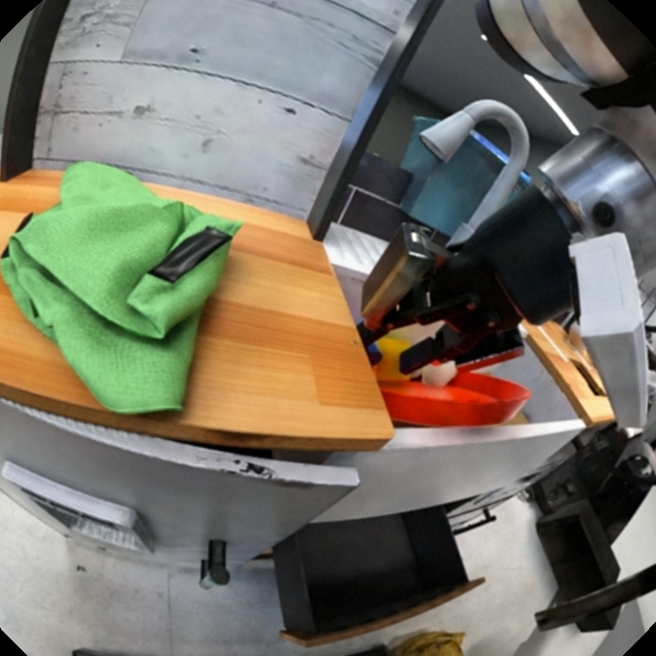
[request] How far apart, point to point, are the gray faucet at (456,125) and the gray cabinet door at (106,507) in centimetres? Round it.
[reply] The gray faucet at (456,125) and the gray cabinet door at (106,507) sit about 41 centimeters from each other.
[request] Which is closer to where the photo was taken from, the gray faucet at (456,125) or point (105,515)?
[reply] Looking at the gray faucet at (456,125) and point (105,515), the camera sits closer to point (105,515).
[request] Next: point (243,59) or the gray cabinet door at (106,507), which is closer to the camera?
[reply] Of point (243,59) and the gray cabinet door at (106,507), the camera is closer to the gray cabinet door at (106,507).
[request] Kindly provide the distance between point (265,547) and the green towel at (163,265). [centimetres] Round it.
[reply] The vector from point (265,547) to the green towel at (163,265) has a length of 24 centimeters.
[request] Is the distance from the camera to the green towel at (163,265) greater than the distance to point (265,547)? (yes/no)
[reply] no
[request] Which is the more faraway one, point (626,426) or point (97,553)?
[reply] Of point (626,426) and point (97,553), the more distant from the viewpoint is point (97,553).
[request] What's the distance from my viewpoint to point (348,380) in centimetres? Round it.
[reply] The range from the camera to point (348,380) is 15 centimeters.
